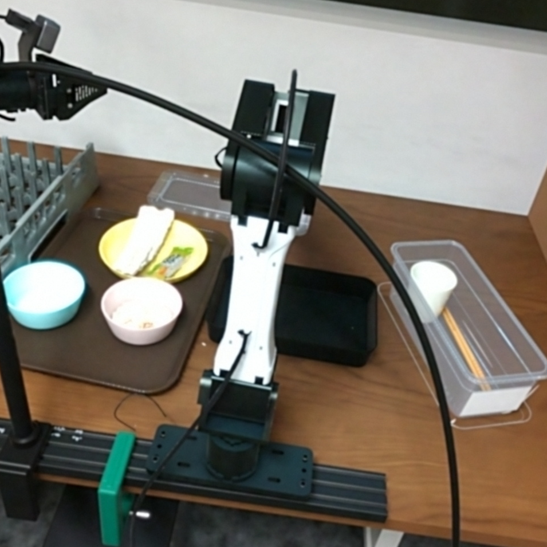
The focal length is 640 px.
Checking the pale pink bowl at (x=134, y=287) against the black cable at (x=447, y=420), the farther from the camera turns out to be the pale pink bowl.
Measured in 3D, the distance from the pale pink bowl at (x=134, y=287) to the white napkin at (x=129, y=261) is 0.062 metres.
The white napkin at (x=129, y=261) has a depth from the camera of 1.065 metres.
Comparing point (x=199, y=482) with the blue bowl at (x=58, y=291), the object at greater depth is the blue bowl at (x=58, y=291).
